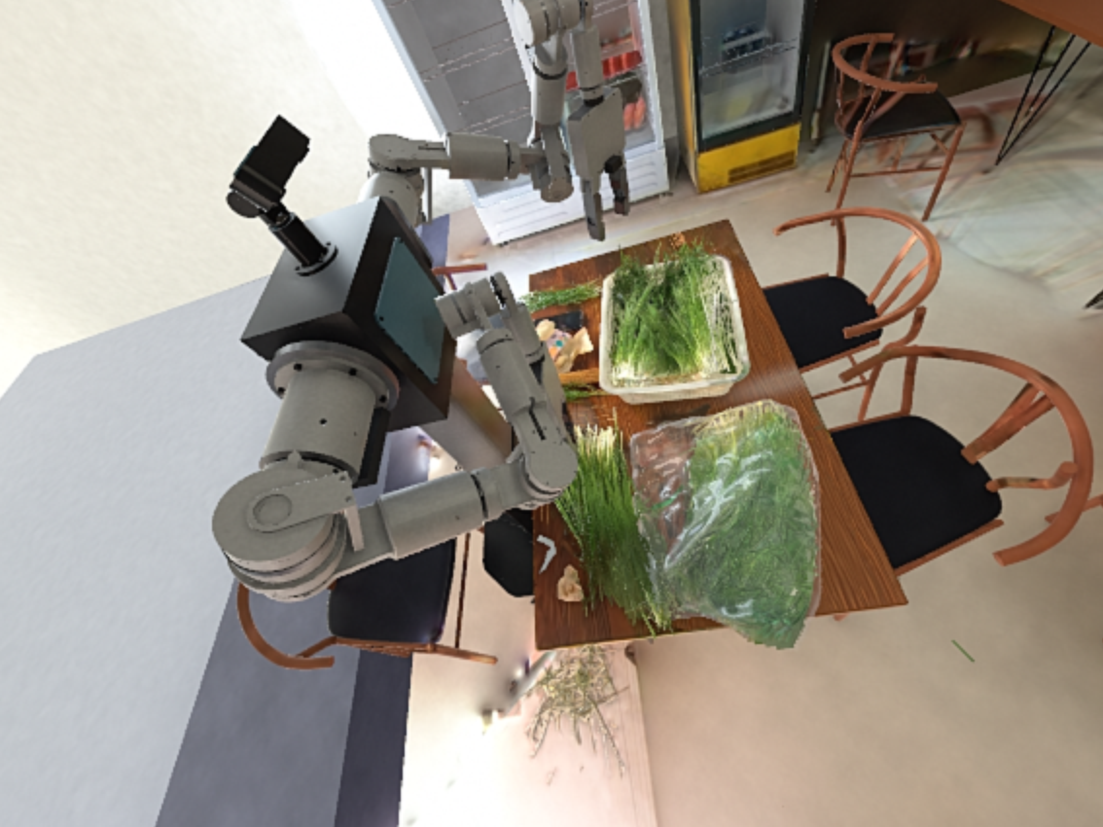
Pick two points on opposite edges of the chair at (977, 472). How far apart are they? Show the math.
True span ~ 52.2 cm
Opposite edges: (918, 344), (1020, 562)
Span in pixels = sqrt((1020 - 918)**2 + (562 - 344)**2) = 241 px
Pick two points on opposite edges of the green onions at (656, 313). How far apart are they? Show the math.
True span ~ 31.7 cm
Opposite edges: (611, 317), (729, 308)
Span in pixels = sqrt((729 - 611)**2 + (317 - 308)**2) = 118 px
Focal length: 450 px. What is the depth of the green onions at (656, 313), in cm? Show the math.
Depth = focal length * true span / span in pixels = 450 * 31.7 / 118 = 120.9 cm
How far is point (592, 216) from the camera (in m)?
1.079
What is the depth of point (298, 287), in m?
0.661
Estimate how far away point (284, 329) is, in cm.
61.5
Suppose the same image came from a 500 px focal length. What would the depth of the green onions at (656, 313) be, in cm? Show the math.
Depth = focal length * true span / span in pixels = 500 * 31.7 / 118 = 134.3 cm
